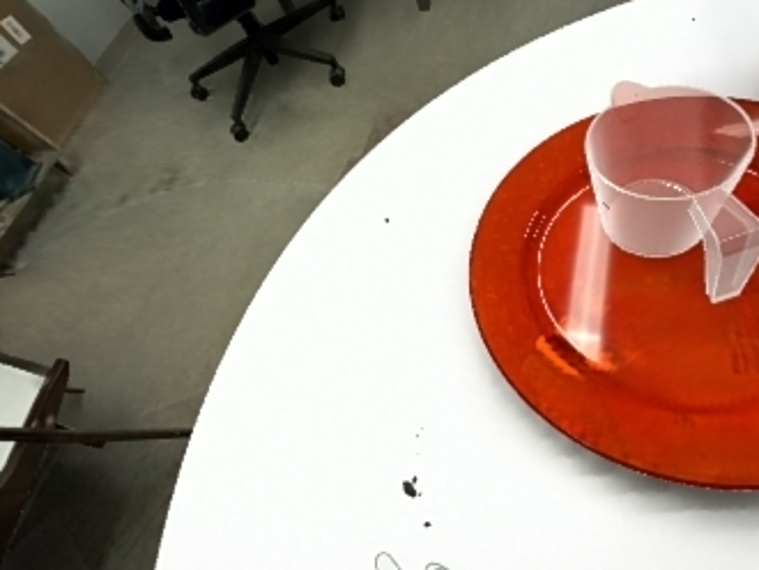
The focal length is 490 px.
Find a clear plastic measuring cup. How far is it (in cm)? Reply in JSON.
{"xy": [681, 157], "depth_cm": 32.0}
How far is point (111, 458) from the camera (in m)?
1.295
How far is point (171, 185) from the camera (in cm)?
183.5
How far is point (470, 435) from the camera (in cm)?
31.9
